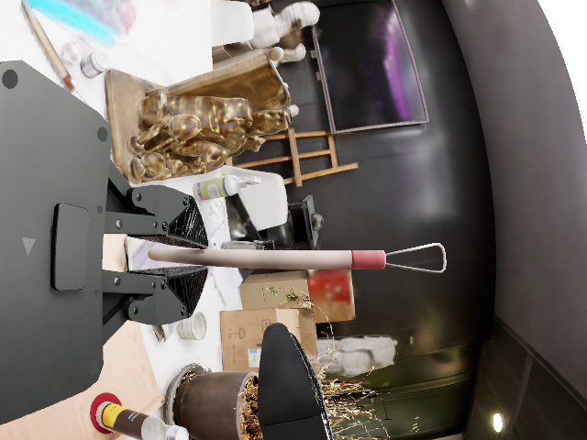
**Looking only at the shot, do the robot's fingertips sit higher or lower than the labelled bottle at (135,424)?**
Higher

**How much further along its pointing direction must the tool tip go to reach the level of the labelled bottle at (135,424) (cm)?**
15.5 cm

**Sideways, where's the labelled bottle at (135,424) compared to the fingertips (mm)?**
Left 221 mm

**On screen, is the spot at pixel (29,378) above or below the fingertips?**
Below

